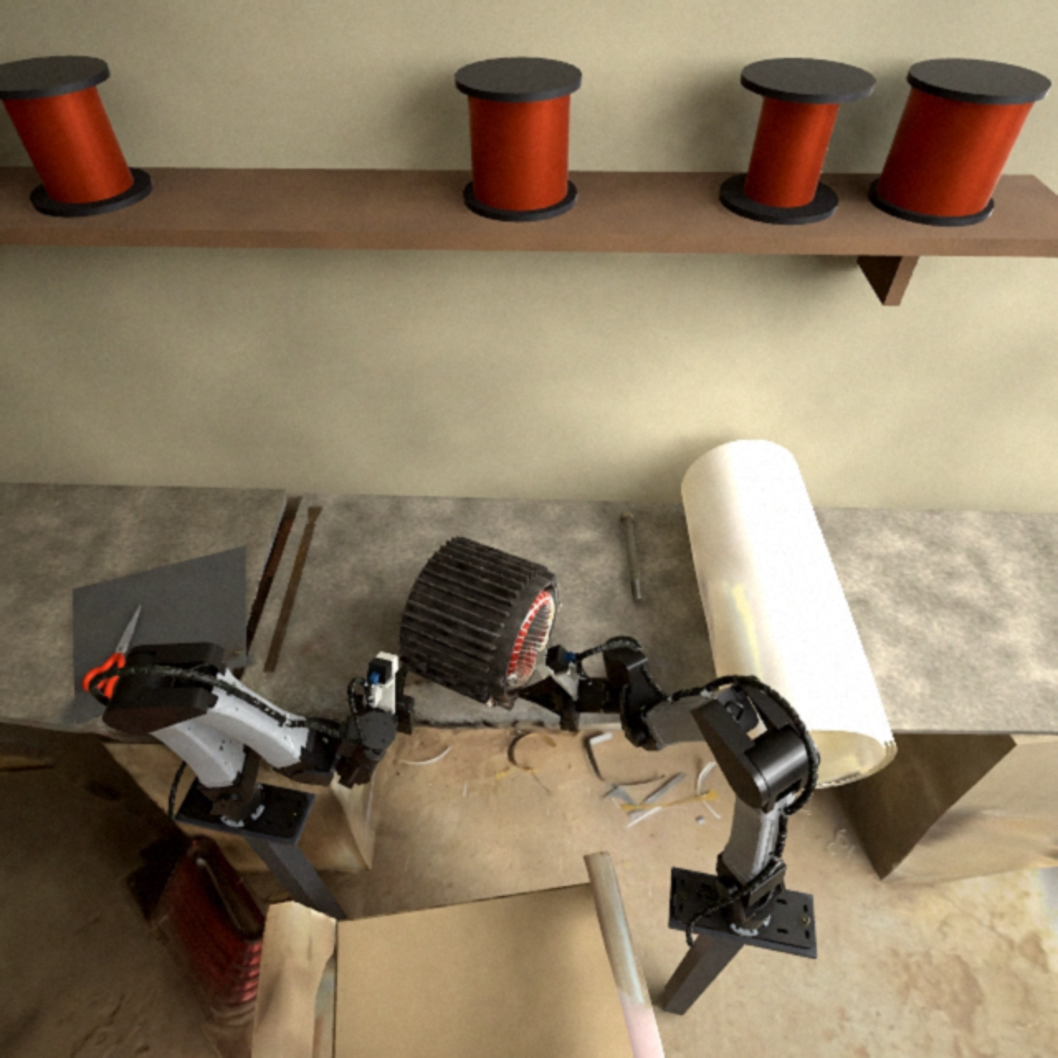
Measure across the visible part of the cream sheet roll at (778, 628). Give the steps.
Real size ≈ 65.0 cm
Edge pixels: (714, 448), (834, 786)
Size in the image = √((834 - 714)² + (786 - 448)²) = 359 px
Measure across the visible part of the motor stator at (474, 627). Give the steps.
Real size ≈ 25.1 cm
Edge pixels: (452, 690), (503, 550)
Size in the image = √((503 - 452)² + (690 - 550)²) = 149 px
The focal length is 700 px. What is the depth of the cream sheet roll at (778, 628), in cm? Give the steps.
Depth = focal length · real size / size in the image = 700 · 65.0 / 359 = 126.7 cm
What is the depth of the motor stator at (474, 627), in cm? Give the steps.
Depth = focal length · real size / size in the image = 700 · 25.1 / 149 = 117.9 cm
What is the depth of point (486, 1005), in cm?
120.8
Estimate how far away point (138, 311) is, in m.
1.332
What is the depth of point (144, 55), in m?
1.023
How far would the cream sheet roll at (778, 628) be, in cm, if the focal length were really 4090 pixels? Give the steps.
Depth = focal length · real size / size in the image = 4090 · 65.0 / 359 = 740.5 cm
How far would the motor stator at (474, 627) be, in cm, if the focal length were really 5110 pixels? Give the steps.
Depth = focal length · real size / size in the image = 5110 · 25.1 / 149 = 860.8 cm
